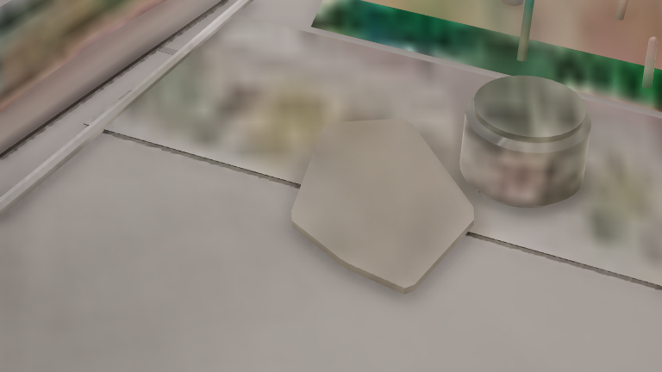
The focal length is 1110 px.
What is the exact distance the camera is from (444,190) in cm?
48.9

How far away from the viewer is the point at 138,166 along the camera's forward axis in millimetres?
514

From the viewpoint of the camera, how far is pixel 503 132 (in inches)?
18.49

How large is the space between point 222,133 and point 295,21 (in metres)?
0.119

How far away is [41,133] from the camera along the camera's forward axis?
535mm

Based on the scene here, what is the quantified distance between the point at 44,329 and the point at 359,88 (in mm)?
213

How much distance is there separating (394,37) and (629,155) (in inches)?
5.92

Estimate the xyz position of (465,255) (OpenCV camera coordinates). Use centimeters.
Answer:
(5.7, 2.9, 46.8)

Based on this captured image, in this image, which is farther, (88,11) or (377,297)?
(88,11)

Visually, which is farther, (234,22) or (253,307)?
(234,22)

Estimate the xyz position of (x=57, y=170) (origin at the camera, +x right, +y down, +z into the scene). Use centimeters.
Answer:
(-12.5, -0.7, 50.8)

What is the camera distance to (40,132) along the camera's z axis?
53.5 centimetres

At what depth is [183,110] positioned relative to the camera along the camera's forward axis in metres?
0.547

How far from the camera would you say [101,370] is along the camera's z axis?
414 mm

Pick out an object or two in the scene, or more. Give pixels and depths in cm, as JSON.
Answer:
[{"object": "small glass jar", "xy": [515, 153], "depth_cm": 46.9}, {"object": "pale pentagonal slab", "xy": [406, 213], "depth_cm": 47.7}]

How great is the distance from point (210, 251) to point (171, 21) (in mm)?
195

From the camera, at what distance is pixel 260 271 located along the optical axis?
18.04 inches

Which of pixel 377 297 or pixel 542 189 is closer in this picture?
pixel 377 297
